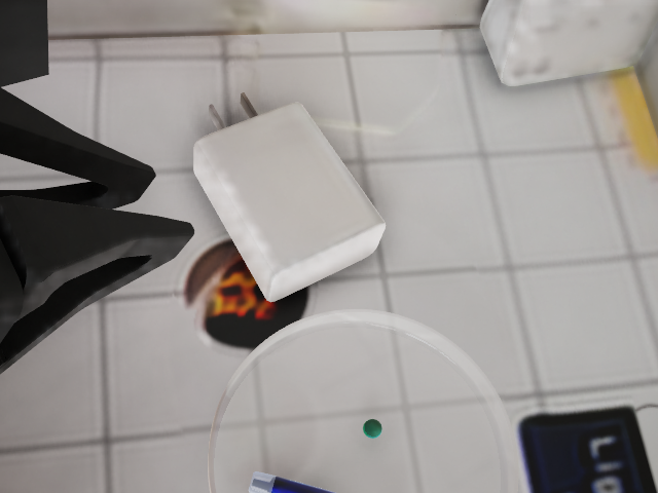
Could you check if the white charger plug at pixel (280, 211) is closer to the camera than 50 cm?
yes
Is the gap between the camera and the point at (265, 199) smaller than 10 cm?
no
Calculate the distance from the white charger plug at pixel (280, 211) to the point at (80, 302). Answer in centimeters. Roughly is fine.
The segment joining the white charger plug at pixel (280, 211) and the point at (80, 302) has a length of 8 cm.
